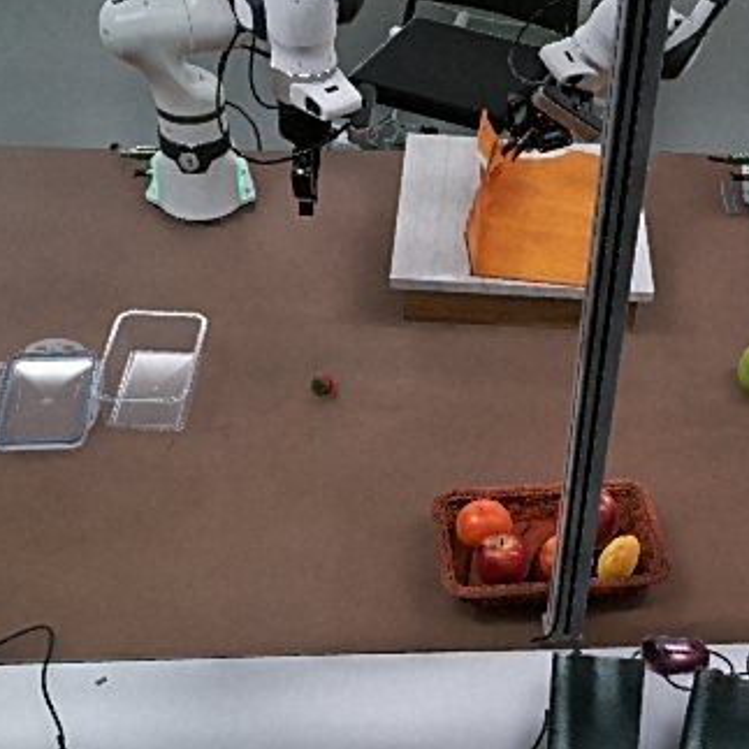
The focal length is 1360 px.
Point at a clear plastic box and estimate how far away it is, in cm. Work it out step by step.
Location: (158, 393)
Edges: (100, 366), (198, 374)
Size in pixels = √((198 − 100)² + (374 − 366)²) = 98 px
Physical size ≈ 14.3 cm
Distance = focal length × physical size ÷ size in pixels = 1360 × 14.3 ÷ 98 = 198.4 cm
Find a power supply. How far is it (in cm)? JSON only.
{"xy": [608, 736], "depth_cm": 156.2}
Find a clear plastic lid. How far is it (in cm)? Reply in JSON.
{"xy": [33, 404], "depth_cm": 198.4}
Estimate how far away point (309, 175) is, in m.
1.893
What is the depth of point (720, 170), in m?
2.644
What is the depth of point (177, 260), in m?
2.282
